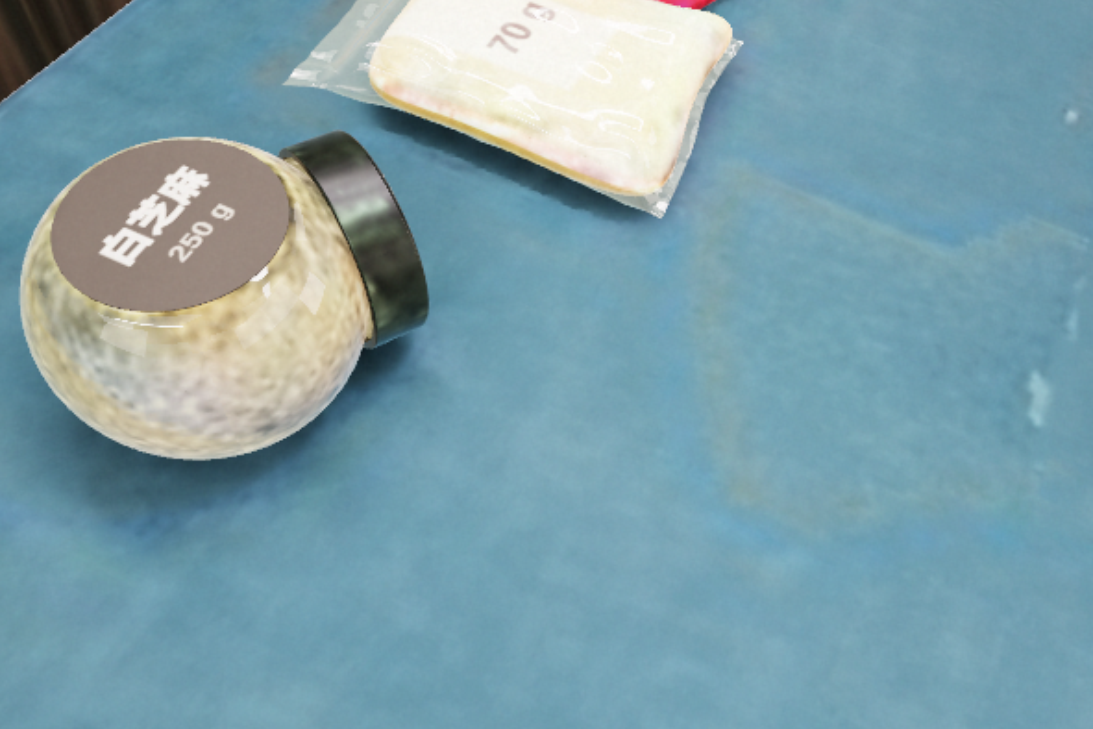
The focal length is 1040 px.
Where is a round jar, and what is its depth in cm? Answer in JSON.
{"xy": [257, 328], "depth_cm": 27.6}
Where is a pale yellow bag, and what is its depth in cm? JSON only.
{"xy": [500, 80], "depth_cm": 39.1}
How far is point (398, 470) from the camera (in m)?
0.329
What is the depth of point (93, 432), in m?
0.324
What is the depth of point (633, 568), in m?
0.320
